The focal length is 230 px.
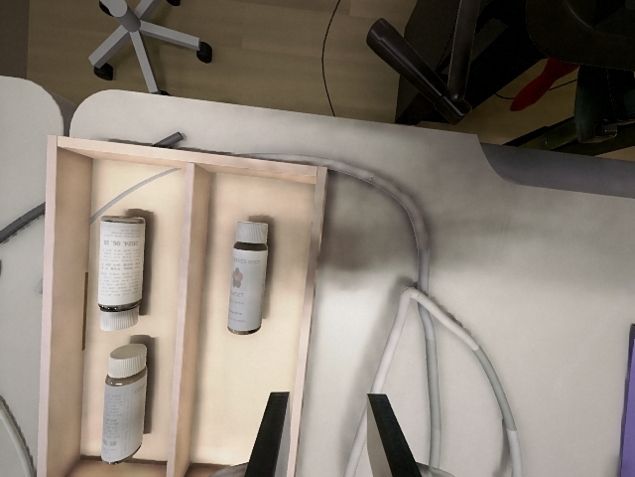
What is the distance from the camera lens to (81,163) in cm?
16.4

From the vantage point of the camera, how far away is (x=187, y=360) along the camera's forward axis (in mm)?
167

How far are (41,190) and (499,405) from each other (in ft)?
1.342

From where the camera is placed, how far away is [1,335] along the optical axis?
0.609 ft

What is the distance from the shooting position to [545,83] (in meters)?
0.257

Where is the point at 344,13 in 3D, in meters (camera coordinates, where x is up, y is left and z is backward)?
(0.843, -0.102, -0.873)

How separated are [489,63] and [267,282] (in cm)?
77.2

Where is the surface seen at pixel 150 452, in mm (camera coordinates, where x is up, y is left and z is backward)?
(-174, 136, -189)

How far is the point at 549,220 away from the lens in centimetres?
19.2

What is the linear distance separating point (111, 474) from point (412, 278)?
28.0 cm

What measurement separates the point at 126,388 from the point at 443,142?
0.296 m

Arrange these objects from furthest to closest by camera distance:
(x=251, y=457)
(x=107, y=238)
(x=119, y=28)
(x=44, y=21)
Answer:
(x=44, y=21) → (x=119, y=28) → (x=107, y=238) → (x=251, y=457)

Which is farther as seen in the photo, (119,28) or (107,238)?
(119,28)

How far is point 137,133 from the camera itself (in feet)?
0.594

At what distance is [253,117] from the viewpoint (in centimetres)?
18.2

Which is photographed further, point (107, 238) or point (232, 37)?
point (232, 37)

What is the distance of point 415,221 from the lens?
0.180m
